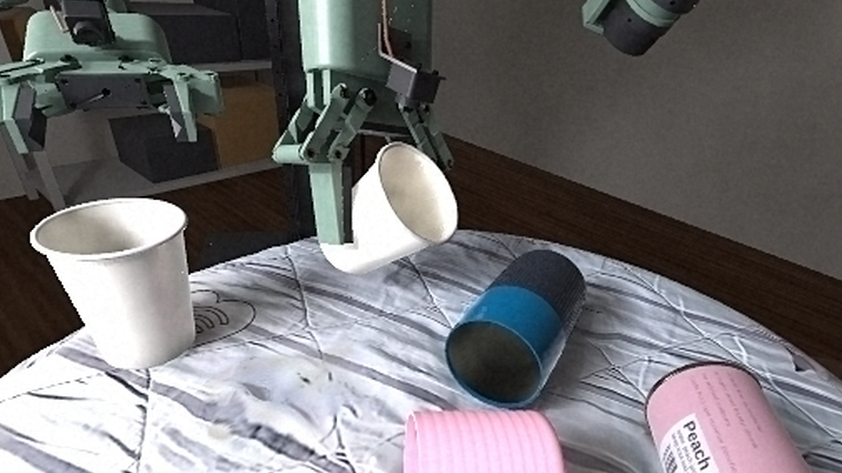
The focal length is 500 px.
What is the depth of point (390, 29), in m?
0.318
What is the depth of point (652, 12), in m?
0.480
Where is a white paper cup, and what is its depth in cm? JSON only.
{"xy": [399, 205], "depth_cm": 37.8}
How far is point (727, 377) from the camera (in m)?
0.258
